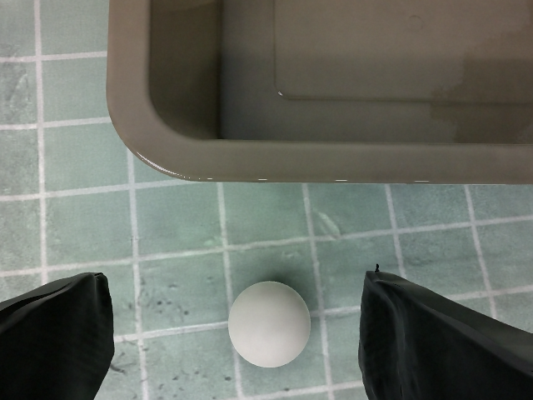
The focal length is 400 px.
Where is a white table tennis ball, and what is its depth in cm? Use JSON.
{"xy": [268, 332], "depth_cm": 17.8}
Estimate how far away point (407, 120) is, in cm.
23.8
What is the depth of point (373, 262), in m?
0.224
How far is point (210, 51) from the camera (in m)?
0.220
